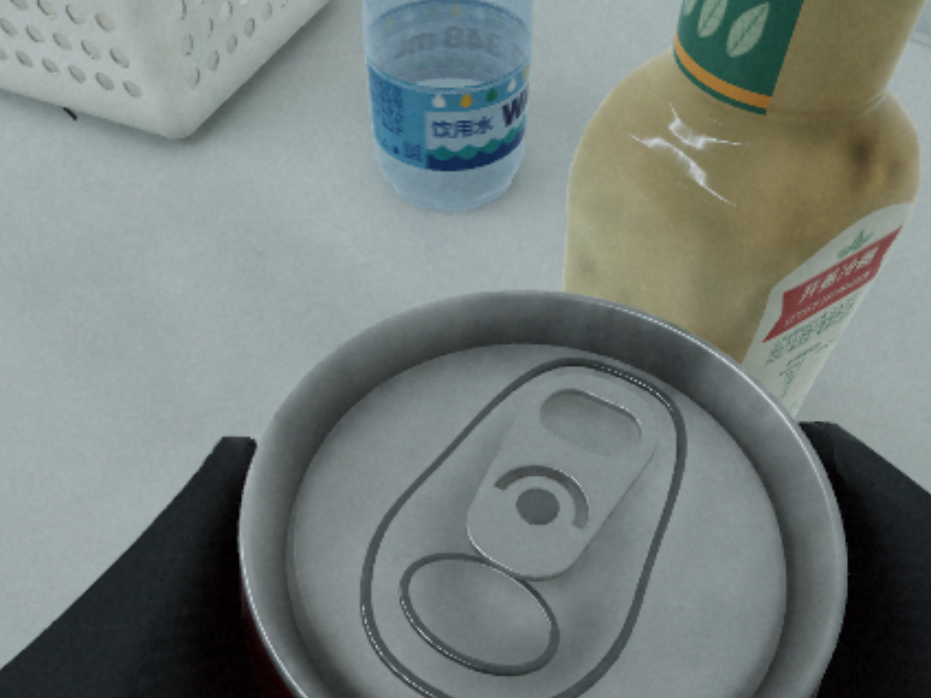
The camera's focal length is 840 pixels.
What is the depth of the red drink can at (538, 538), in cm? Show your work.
Physical span: about 5.3 cm
Edge pixels: (239, 538), (845, 538)
Apparent span = 845 - 239 = 606 px
Distance from the camera = focal length * physical span / apparent span = 840 * 5.3 / 606 = 7.3 cm
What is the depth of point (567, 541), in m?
0.075
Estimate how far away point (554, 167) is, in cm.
37.6
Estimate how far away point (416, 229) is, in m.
0.352
